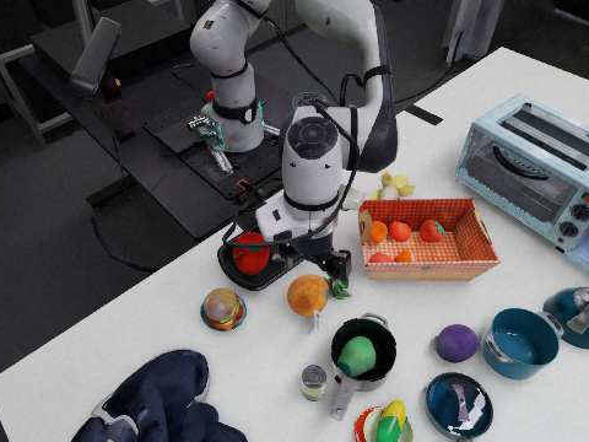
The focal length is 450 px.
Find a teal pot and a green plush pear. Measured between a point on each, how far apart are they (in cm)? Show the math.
Teal pot: at (536, 340), depth ≈ 86.3 cm
Green plush pear: at (358, 362), depth ≈ 81.2 cm
Difference across the image ≈ 35.2 cm
Depth difference = 86.3 - 81.2 = 5.1 cm
Distance = sqrt(difference across the image^2 + depth difference^2) = sqrt(35.2^2 + 5.1^2) = 35.6 cm
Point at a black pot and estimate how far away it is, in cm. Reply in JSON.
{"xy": [382, 350], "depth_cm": 86.8}
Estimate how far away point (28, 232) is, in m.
2.113
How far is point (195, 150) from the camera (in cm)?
133.8
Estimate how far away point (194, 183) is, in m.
1.265
